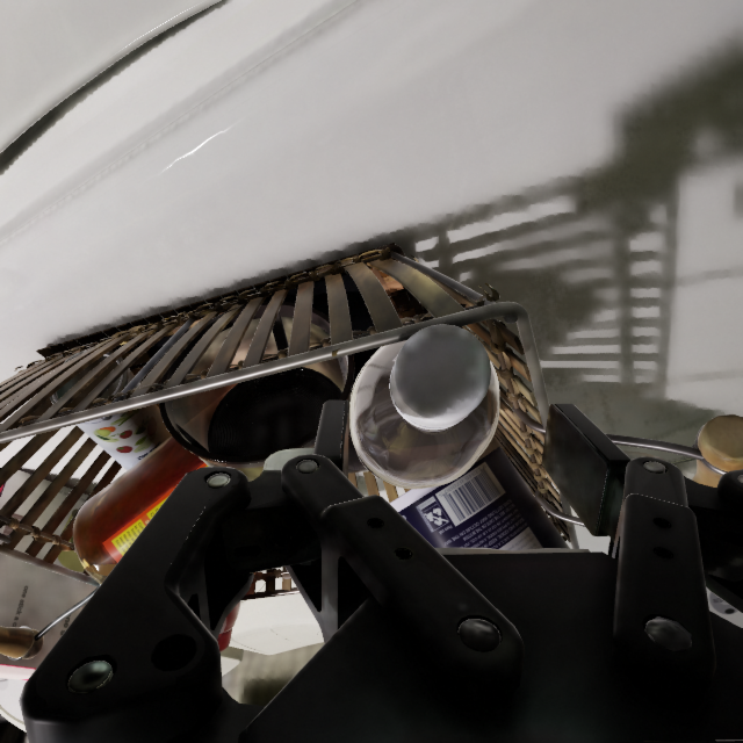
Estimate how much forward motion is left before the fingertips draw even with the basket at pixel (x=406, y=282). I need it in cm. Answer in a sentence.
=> The axial distance from the jaws to the basket at pixel (x=406, y=282) is 5.9cm.
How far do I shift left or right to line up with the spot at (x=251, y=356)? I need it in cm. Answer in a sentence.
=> Taken left-right from the claw, the spot at (x=251, y=356) is located 6.7cm to the left.
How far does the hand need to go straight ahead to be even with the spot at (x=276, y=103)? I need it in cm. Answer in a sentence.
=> Moving straight along its axis, the tool tip reaches the level of the spot at (x=276, y=103) after 8.7cm.
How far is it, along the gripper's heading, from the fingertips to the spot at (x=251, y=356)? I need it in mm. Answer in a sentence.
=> Looking down the gripper's axis, the fingertips are behind the spot at (x=251, y=356) by 41mm.
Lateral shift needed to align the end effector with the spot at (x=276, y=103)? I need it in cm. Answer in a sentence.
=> Compared with the fingertips, the spot at (x=276, y=103) sits off to the side by 5.7cm to the left.
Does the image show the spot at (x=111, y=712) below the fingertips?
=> Yes.
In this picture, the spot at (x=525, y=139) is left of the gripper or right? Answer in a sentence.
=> To grasp the spot at (x=525, y=139), the jaws have to slide right.
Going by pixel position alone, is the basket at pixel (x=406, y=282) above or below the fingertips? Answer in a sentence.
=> In the frame, the basket at pixel (x=406, y=282) is above the fingertips.
